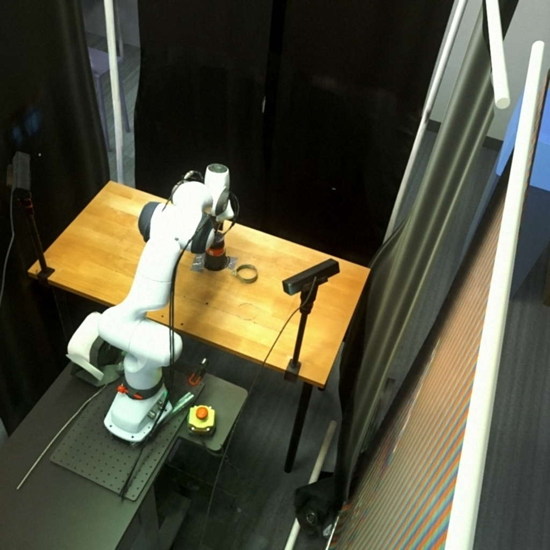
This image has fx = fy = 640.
measured distance the stop button @ (199, 424) to the spot at pixel (61, 332): 1.2 m.
the spot at pixel (438, 492)/the curved shell @ (81, 351) closer to camera: The spot at pixel (438, 492).
sensor-to-spot at pixel (111, 412) distance: 2.0 m.
depth to the stop button @ (199, 424): 2.0 m.
the spot at pixel (61, 332) camera range: 3.0 m.
